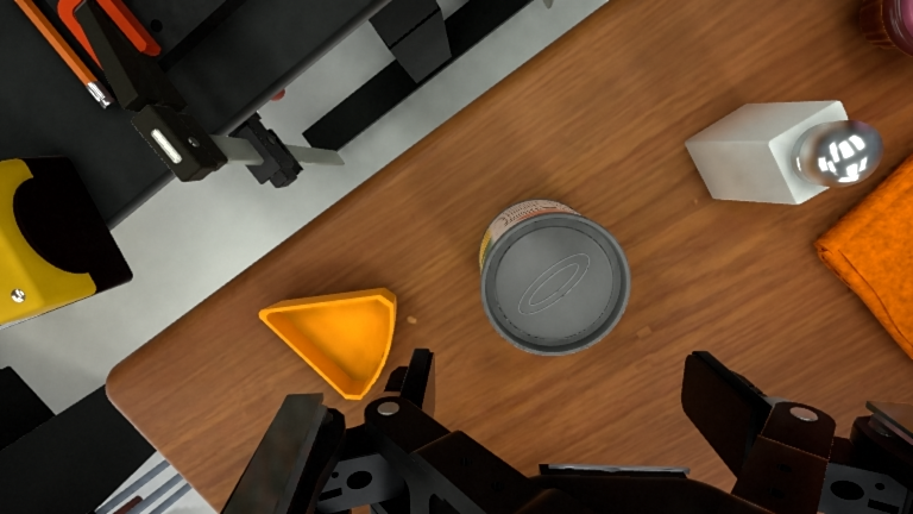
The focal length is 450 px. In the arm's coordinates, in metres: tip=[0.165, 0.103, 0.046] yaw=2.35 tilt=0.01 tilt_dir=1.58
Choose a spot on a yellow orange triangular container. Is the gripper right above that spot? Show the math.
Yellow orange triangular container: at (352, 358)
Where the gripper would land: (539, 329)
Error right in the picture ≈ -0.100 m
Error up in the picture ≈ -0.039 m
Picture right, in the arm's axes = (cos(yaw), sin(yaw)) = (cos(2.35), sin(2.35)) = (-0.703, 0.711)
Picture up, in the arm's axes = (-sin(yaw), cos(yaw)) = (-0.711, -0.703)
Move = error right × picture right + error up × picture up = -0.100 × (-0.703, 0.711) + (-0.039) × (-0.711, -0.703) = (0.098, -0.044) m
Target = tip + move = (0.165, 0.103) + (0.098, -0.044) = (0.263, 0.059) m
Length of the move = √(0.098² + (-0.044)²) = 0.107 m
Lined up (within 0.02 m)? 0.107 ≥ 0.02, so no
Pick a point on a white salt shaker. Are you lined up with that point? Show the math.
White salt shaker: at (736, 155)
Where the gripper would land: (539, 329)
Error right in the picture ≈ 0.084 m
Error up in the picture ≈ 0.076 m
Picture right, in the arm's axes = (cos(yaw), sin(yaw)) = (cos(2.35), sin(2.35)) = (-0.703, 0.711)
Picture up, in the arm's axes = (-sin(yaw), cos(yaw)) = (-0.711, -0.703)
Move = error right × picture right + error up × picture up = 0.084 × (-0.703, 0.711) + 0.076 × (-0.711, -0.703) = (-0.113, 0.006) m
Target = tip + move = (0.165, 0.103) + (-0.113, 0.006) = (0.052, 0.109) m
Length of the move = √((-0.113)² + 0.006²) = 0.113 m
Lined up (within 0.02 m)? 0.113 ≥ 0.02, so no
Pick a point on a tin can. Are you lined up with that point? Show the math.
Tin can: at (508, 212)
Where the gripper would land: (539, 329)
Error right in the picture ≈ -0.012 m
Error up in the picture ≈ 0.047 m
Picture right, in the arm's axes = (cos(yaw), sin(yaw)) = (cos(2.35), sin(2.35)) = (-0.703, 0.711)
Picture up, in the arm's axes = (-sin(yaw), cos(yaw)) = (-0.711, -0.703)
Move = error right × picture right + error up × picture up = -0.012 × (-0.703, 0.711) + 0.047 × (-0.711, -0.703) = (-0.025, -0.042) m
Target = tip + move = (0.165, 0.103) + (-0.025, -0.042) = (0.140, 0.061) m
Length of the move = √((-0.025)² + (-0.042)²) = 0.049 m
Lined up (within 0.02 m)? 0.049 ≥ 0.02, so no
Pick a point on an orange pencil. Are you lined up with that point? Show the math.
Orange pencil: at (41, 23)
Where the gripper would land: (539, 329)
Error right in the picture ≈ -0.258 m
Error up in the picture ≈ 0.145 m
Picture right, in the arm's axes = (cos(yaw), sin(yaw)) = (cos(2.35), sin(2.35)) = (-0.703, 0.711)
Picture up, in the arm's axes = (-sin(yaw), cos(yaw)) = (-0.711, -0.703)
Move = error right × picture right + error up × picture up = -0.258 × (-0.703, 0.711) + 0.145 × (-0.711, -0.703) = (0.078, -0.285) m
Target = tip + move = (0.165, 0.103) + (0.078, -0.285) = (0.243, -0.182) m
Length of the move = √(0.078² + (-0.285)²) = 0.295 m
Lined up (within 0.02 m)? 0.295 ≥ 0.02, so no
